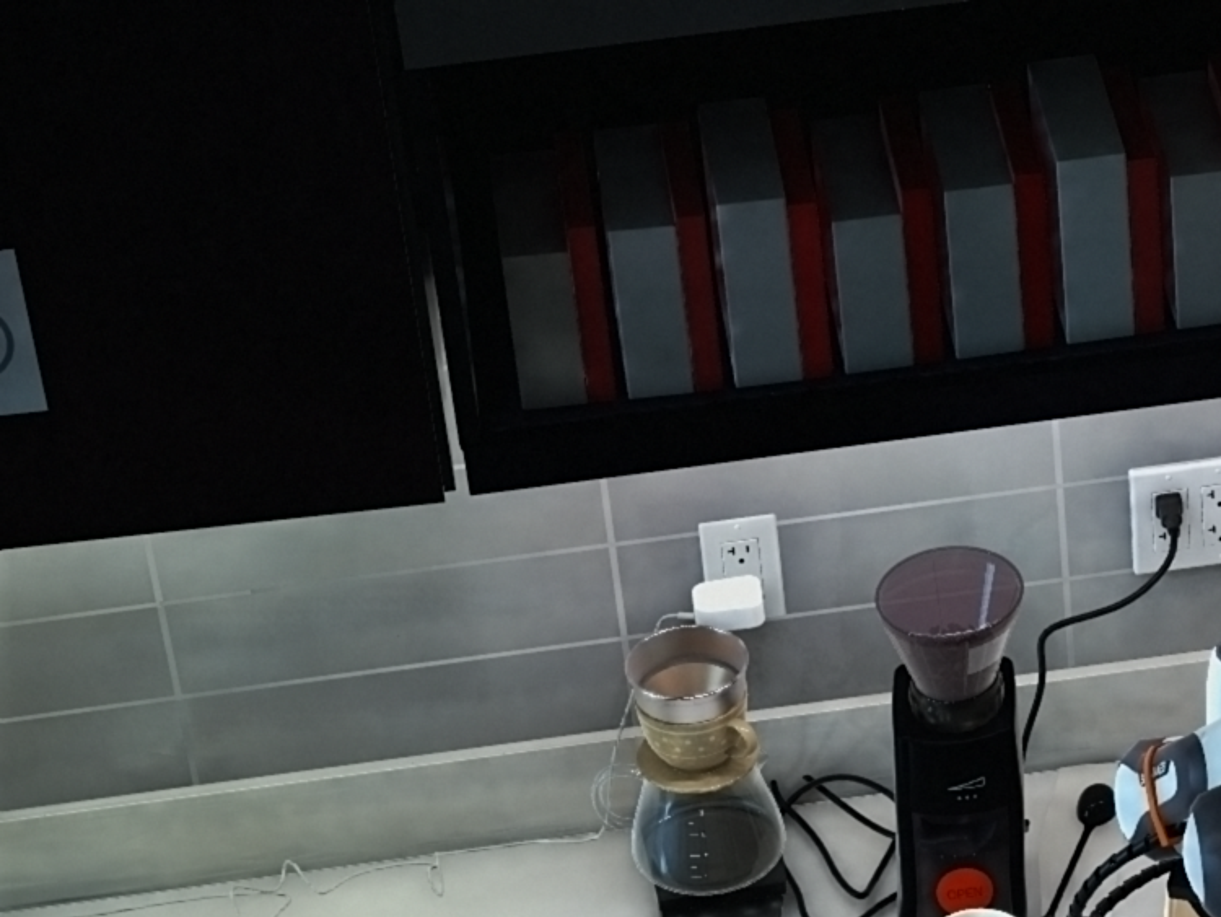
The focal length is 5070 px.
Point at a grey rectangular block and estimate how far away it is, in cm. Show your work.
Location: (849, 194)
Edges: (850, 115), (874, 369)
Span in the image = √((874 − 850)² + (369 − 115)²) = 255 px
Actual span ≈ 21.2 cm
Distance = focal length × actual span / span in the image = 5070 × 21.2 / 255 = 421.5 cm
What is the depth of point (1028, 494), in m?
4.55
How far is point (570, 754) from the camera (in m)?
4.64
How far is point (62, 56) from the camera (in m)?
3.77
